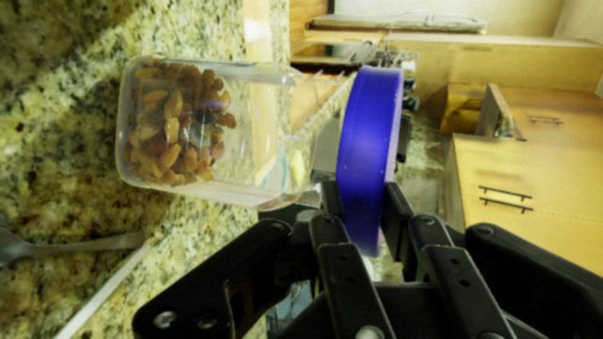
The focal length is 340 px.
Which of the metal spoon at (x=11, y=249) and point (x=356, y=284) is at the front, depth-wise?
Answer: Point (x=356, y=284) is nearer.
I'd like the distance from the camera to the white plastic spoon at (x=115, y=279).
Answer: The depth is 30.0 centimetres.
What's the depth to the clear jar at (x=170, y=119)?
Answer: Around 26.2 centimetres.
